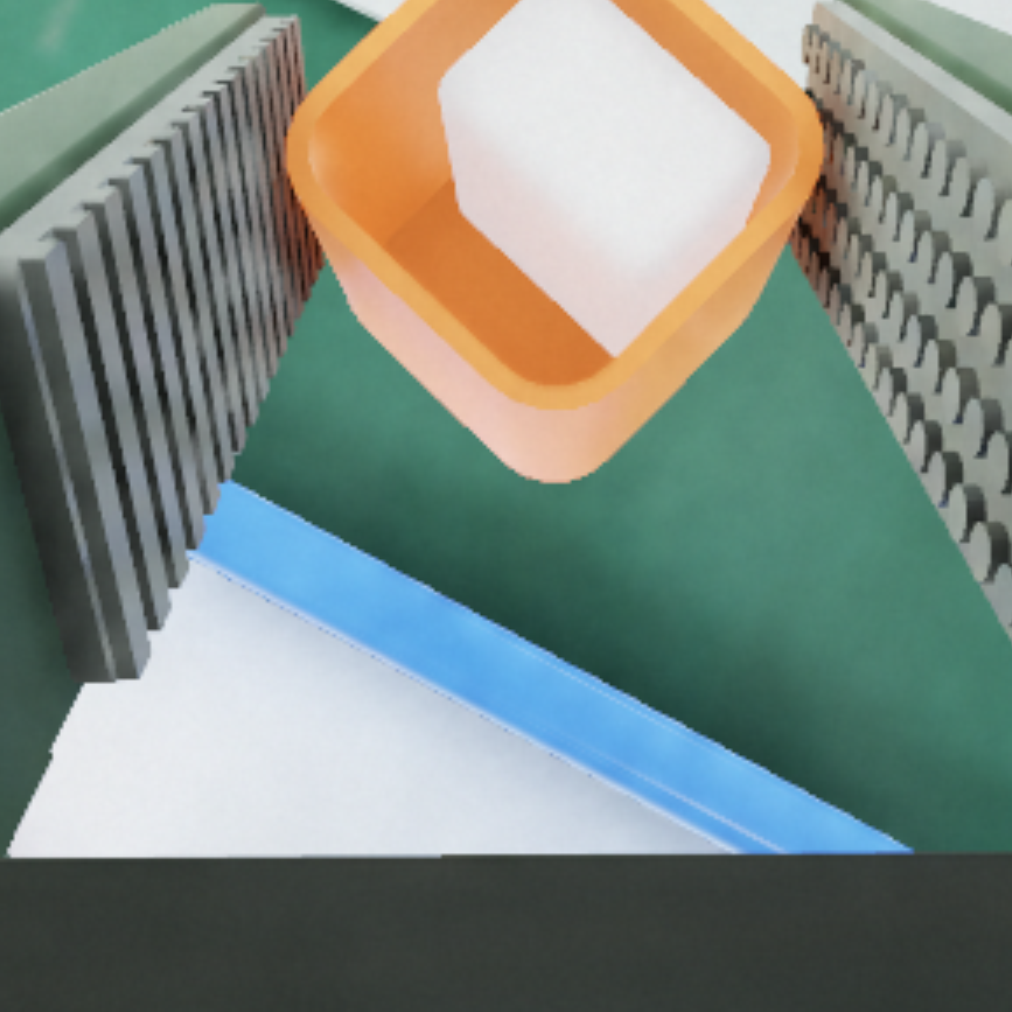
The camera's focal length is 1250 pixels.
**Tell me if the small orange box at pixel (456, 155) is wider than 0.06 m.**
nope

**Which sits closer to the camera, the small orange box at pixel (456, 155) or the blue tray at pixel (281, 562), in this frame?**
small orange box

